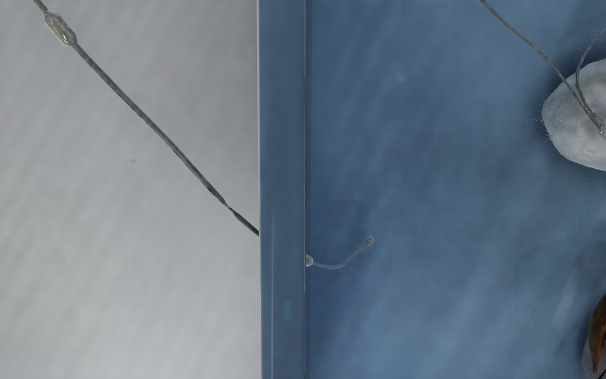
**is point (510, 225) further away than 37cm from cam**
no

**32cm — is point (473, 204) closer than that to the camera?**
yes

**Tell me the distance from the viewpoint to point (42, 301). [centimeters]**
Around 16.5cm.

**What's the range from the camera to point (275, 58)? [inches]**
3.0in, roughly.

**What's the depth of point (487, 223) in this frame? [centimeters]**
Its depth is about 16.8cm.

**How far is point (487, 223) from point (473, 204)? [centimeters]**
It's about 0.7cm.

